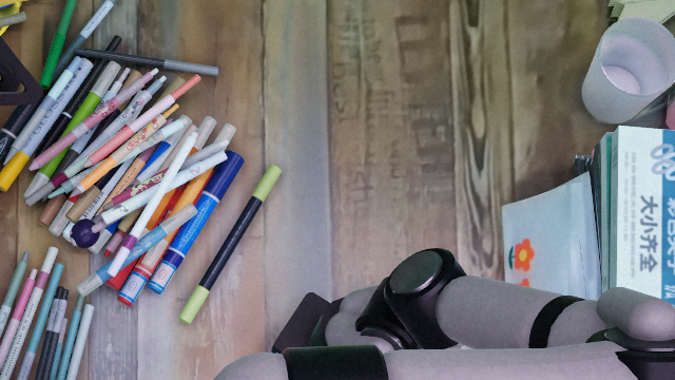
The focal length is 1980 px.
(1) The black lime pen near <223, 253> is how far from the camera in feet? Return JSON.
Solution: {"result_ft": 5.9}
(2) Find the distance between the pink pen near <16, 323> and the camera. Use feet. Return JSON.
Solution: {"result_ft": 5.8}
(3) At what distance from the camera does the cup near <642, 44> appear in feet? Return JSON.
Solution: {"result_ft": 6.0}
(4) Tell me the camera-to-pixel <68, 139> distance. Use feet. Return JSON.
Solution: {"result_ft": 5.9}
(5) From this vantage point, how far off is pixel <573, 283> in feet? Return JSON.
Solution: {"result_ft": 5.8}
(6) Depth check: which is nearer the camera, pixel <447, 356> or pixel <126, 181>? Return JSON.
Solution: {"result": "pixel <447, 356>"}
